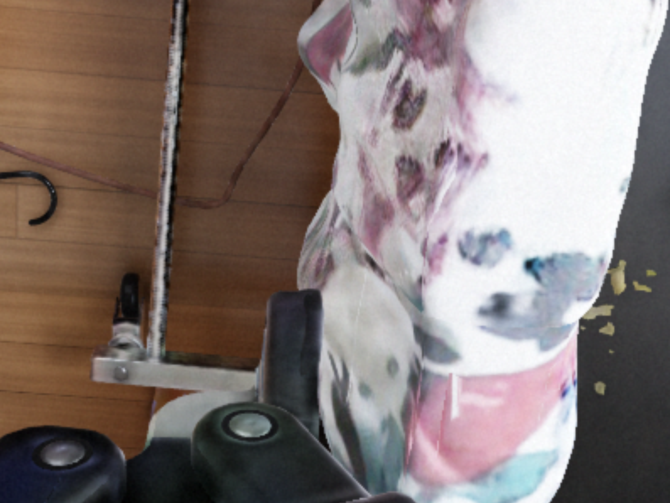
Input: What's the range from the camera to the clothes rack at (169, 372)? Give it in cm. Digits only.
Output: 107
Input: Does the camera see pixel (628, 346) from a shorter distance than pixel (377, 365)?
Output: no
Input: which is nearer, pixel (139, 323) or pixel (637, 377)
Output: pixel (637, 377)
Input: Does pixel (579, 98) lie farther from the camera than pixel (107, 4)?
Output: no
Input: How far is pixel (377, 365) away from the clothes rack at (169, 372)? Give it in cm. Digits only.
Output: 81
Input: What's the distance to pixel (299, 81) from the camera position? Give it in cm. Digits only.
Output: 111
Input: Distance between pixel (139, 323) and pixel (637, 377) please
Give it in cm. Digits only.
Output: 53
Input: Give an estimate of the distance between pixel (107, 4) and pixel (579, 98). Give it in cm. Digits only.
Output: 91
